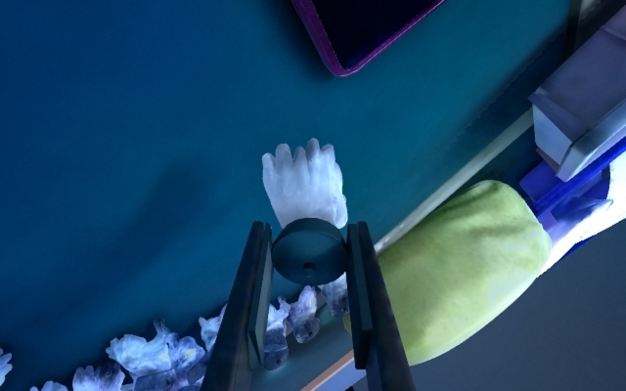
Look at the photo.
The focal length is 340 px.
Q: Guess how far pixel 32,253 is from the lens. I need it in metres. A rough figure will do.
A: 0.16 meters
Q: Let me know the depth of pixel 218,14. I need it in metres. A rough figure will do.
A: 0.13 meters
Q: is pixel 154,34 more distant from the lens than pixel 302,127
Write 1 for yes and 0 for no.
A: 0
